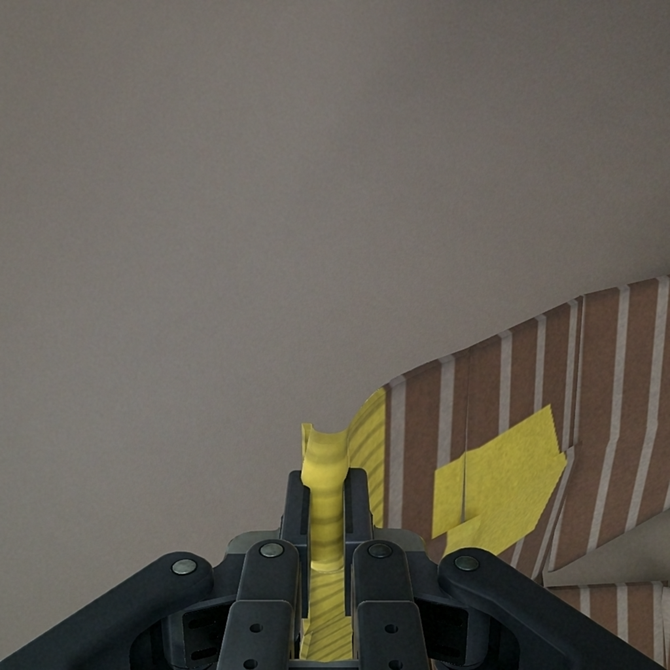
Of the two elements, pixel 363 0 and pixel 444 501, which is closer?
pixel 444 501

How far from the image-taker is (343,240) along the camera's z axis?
416 mm

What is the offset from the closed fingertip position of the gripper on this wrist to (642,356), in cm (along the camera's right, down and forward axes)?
(14.7, -3.7, 14.1)

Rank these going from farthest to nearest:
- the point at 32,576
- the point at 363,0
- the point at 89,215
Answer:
1. the point at 32,576
2. the point at 89,215
3. the point at 363,0

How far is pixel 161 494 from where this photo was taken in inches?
19.81

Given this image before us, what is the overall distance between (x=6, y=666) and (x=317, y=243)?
31.3cm

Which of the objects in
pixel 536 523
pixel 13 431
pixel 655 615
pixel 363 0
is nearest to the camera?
pixel 536 523

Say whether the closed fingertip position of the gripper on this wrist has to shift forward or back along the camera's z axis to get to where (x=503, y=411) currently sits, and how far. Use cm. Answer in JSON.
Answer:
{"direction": "forward", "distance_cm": 8.3}

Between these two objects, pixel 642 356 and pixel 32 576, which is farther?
pixel 32 576

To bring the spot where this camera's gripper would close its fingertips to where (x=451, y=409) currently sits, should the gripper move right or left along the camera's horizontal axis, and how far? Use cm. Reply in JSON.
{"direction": "right", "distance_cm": 4.4}

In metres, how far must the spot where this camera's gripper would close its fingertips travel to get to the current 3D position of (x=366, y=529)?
0.036

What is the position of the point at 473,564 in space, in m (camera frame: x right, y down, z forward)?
(0.029, 0.048, 0.158)

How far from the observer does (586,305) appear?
12.85 inches

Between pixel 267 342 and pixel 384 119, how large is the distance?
146mm

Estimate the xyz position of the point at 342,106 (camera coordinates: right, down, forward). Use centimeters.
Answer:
(0.4, -12.1, 39.4)

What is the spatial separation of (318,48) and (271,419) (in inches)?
8.55

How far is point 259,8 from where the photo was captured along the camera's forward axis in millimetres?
390

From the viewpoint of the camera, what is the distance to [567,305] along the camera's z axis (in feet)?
1.034

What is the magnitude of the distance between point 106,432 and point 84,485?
4.8 centimetres

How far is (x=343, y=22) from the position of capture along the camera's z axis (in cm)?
38.2

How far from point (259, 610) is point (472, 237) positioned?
29.1 centimetres

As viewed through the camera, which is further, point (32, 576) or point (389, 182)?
point (32, 576)

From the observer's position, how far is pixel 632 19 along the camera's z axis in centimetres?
34.8

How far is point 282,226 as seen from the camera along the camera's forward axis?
0.423 m

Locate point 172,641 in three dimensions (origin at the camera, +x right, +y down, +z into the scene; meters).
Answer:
(-0.034, 0.065, 0.158)

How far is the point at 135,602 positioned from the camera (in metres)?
0.148

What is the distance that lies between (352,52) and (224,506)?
11.50 inches
